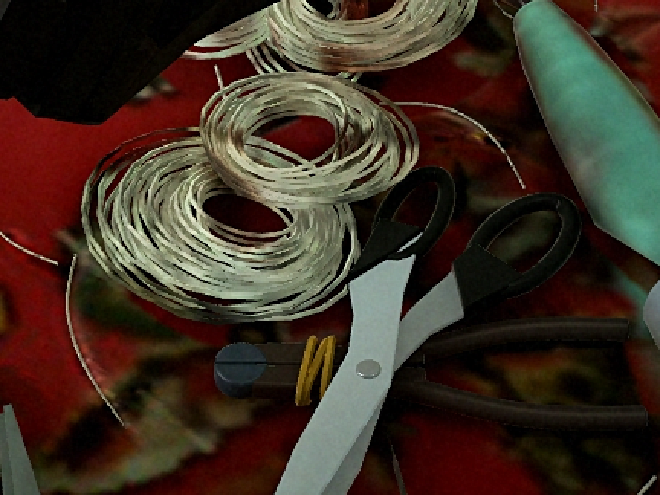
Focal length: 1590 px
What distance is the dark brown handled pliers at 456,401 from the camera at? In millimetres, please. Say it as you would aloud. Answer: three hundred seventy millimetres
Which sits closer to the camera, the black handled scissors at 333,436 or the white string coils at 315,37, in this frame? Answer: the black handled scissors
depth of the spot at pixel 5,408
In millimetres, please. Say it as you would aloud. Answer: three hundred sixty-four millimetres
